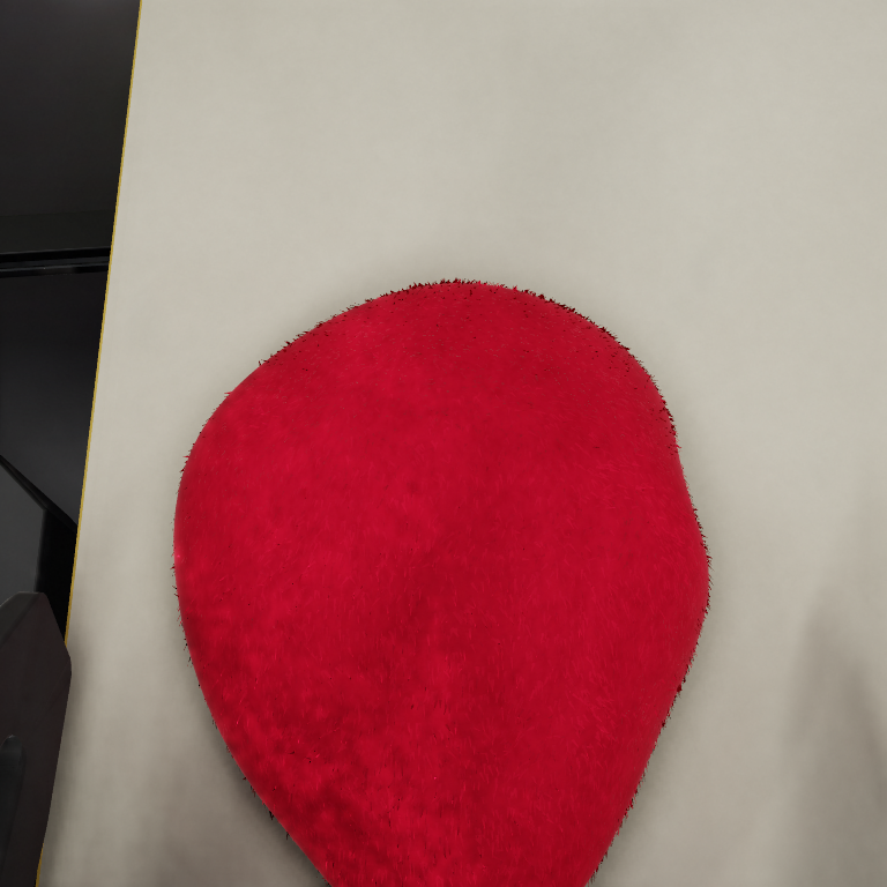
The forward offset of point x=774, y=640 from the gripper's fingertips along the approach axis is 0.013 m.
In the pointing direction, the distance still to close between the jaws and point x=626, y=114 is 0.089 m.
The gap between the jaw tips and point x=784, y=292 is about 0.075 m.
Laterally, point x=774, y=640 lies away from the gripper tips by 0.038 m right.
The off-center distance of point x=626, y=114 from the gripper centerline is 0.024 m right.
